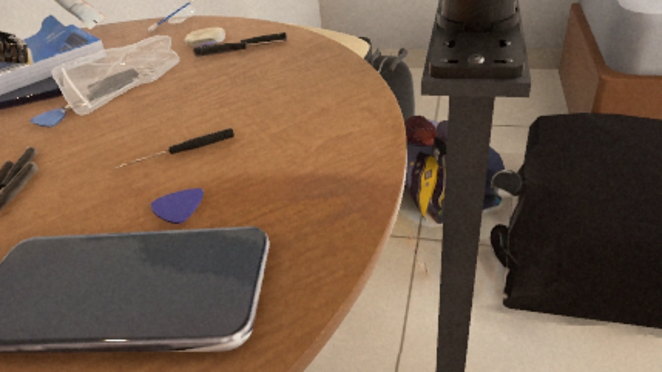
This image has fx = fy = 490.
[request] Give me the depth of point (378, 317).
[reply] 1159 mm.
[request] dist the clear zip bag at (151, 62) to the small black handled screwdriver at (189, 145)?
[reply] 161 mm.
[request] Looking at this photo, what's the depth of the clear zip bag at (151, 62)?
[reply] 457 mm.
[request] The purple-blue pick at (168, 212): more than 200 mm from the lens or not? Reply YES or NO.
[reply] YES.
[request] At what distance from the camera does point (383, 141) appear?
[reply] 332 mm.
[request] Looking at this photo, what's the depth of the small black handled screwdriver at (189, 145)?
[reply] 342 mm.
[request] Say which is more distant from the camera: the phone at (65, 281) or point (610, 252).
[reply] Point (610, 252).
[request] How far back from the lens is point (628, 13)?
[reply] 1290 mm.
